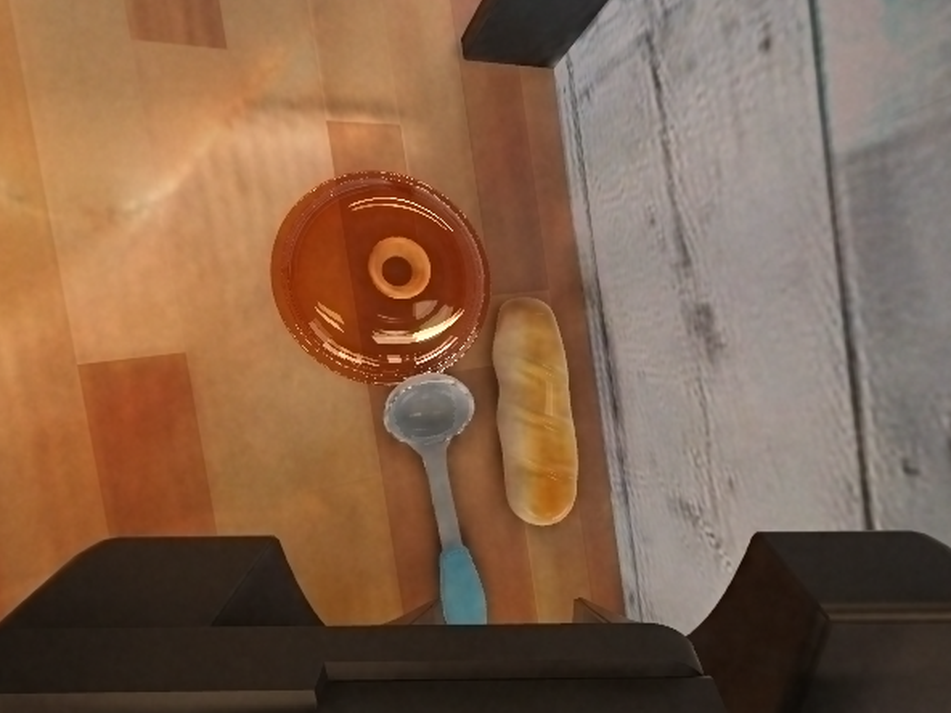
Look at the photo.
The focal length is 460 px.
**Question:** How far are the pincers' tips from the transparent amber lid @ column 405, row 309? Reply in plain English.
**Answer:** The transparent amber lid @ column 405, row 309 sits 112 mm from the gripper's fingertips.

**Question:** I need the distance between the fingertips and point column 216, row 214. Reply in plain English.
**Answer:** Measured from the fingertips, point column 216, row 214 is 172 mm away.

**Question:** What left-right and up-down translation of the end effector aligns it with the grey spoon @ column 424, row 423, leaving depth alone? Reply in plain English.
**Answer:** Relative to where the gripper currently aims, the grey spoon @ column 424, row 423 lies 34 mm to the left and 32 mm up.

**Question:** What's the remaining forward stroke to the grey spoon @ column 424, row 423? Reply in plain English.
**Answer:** The gripper's remaining advance to be level with the grey spoon @ column 424, row 423 is 64 mm.

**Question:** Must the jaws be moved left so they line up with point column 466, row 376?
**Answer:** Yes

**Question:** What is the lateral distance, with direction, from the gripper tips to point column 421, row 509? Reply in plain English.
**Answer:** The off-center distance of point column 421, row 509 from the gripper centerline is 36 mm to the left.

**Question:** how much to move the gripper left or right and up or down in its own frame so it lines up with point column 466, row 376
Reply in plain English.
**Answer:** In the gripper frame, pointing the fingers straight at point column 466, row 376 calls for a shift of 18 mm to the left and 46 mm up.

